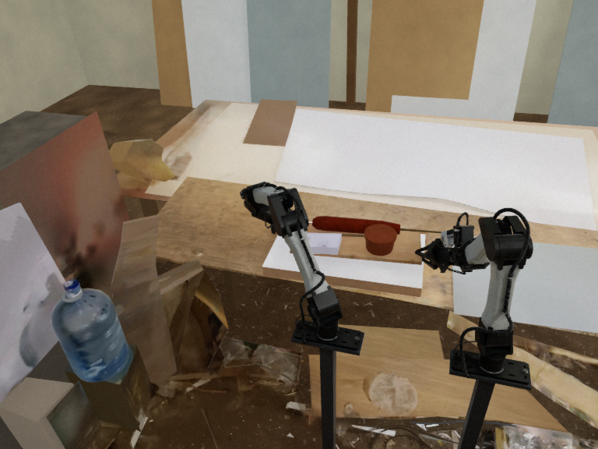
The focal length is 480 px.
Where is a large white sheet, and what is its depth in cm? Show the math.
Pixel: (366, 156)
Opposite edges: (285, 145), (589, 184)
Size in pixels = sqrt((589 - 285)**2 + (184 - 145)**2) = 306 px
Actual size ~ 156.0 cm
Distance = focal length * actual size / size in pixels = 480 * 156.0 / 306 = 244.7 cm
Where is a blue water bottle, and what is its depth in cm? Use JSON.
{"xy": [95, 345], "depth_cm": 175.0}
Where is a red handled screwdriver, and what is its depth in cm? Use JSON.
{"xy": [328, 224], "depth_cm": 170.0}
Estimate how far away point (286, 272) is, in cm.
165.8
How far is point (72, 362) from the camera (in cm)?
180.6
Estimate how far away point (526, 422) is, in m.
1.936
